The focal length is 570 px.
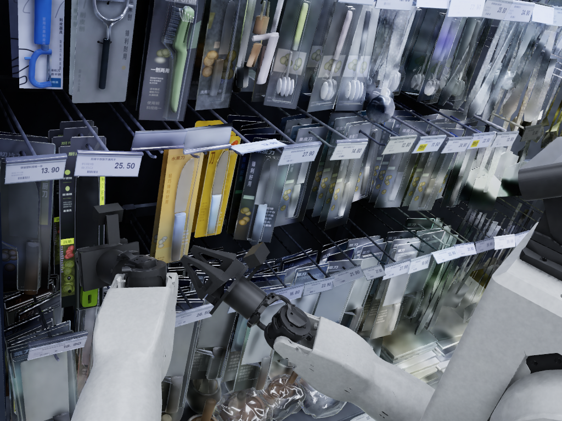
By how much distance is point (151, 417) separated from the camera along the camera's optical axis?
2.156 feet

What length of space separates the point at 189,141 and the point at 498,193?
3.431ft

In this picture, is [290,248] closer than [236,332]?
No

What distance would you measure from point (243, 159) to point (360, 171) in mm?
413

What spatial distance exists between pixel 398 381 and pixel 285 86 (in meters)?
0.600

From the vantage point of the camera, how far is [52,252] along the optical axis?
1.140 metres

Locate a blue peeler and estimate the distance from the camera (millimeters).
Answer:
(45, 27), 866 millimeters

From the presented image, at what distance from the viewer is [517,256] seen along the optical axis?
0.574 meters

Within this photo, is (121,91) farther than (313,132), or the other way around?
(313,132)

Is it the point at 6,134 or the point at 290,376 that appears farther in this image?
the point at 290,376

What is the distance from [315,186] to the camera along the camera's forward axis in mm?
1455

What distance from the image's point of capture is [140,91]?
991 mm

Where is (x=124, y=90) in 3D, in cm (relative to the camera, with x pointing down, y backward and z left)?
(-20.3, -95.7, 26.5)

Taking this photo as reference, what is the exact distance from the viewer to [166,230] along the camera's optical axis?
1.125 metres

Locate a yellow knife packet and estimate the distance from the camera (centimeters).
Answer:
[216,206], 117.6 centimeters

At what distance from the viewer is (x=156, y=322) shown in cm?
74.2

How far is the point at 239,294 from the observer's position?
3.158 ft

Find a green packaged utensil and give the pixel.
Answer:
(174, 22)

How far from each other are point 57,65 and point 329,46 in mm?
514

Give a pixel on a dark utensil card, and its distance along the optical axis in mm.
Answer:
(213, 76), 1047 mm

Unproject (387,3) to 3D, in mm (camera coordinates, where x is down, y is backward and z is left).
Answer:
(-367, -1003, -189)
